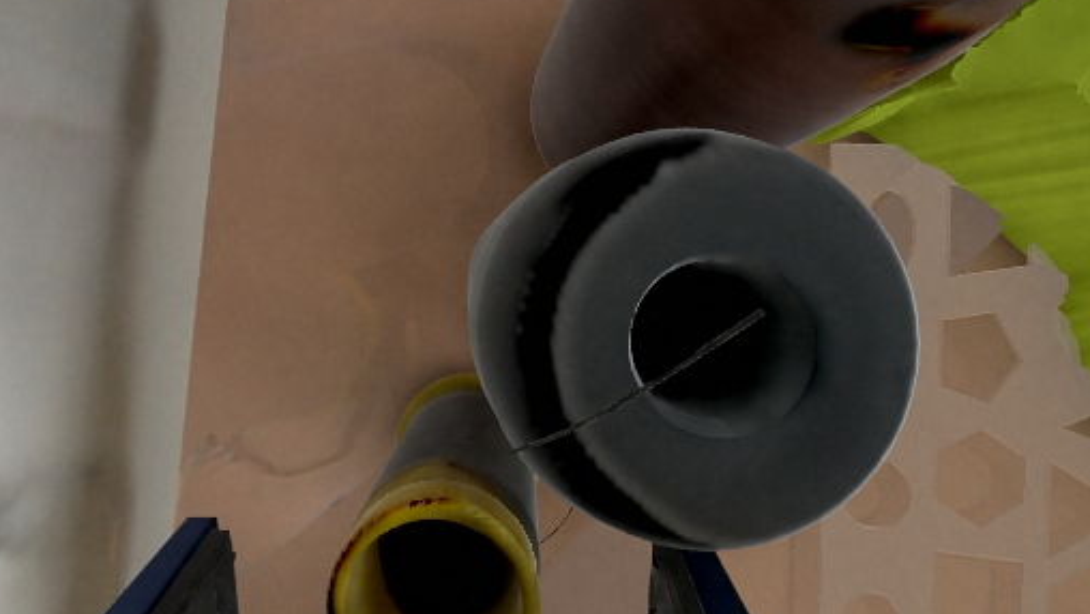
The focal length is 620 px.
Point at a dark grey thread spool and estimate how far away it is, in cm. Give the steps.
Position in the image: (623, 323)
Endpoints: (500, 422), (898, 255)
Apparent size = √((898 - 500)² + (422 - 255)²) = 432 px
True size ≈ 3.0 cm
Depth = focal length · true size / apparent size = 620 · 3.0 / 432 = 4.3 cm
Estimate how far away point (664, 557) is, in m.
0.07
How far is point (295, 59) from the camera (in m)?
0.16
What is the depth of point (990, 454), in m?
0.16
